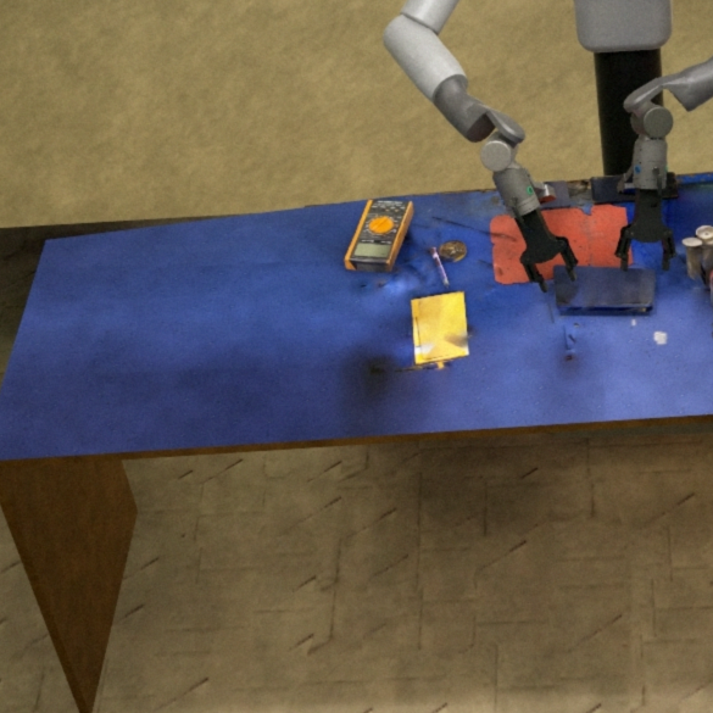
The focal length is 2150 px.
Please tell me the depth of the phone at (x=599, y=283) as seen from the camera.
Maybe 385 centimetres.
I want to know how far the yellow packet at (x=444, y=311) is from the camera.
I'd estimate 389 centimetres.
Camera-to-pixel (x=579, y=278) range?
Its depth is about 387 centimetres.
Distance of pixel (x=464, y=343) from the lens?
Roughly 382 centimetres.
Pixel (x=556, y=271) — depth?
389 centimetres, roughly.
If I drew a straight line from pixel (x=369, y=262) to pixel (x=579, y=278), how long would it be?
They're about 40 centimetres apart.
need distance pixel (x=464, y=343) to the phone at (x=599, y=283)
Looks like 27 centimetres.
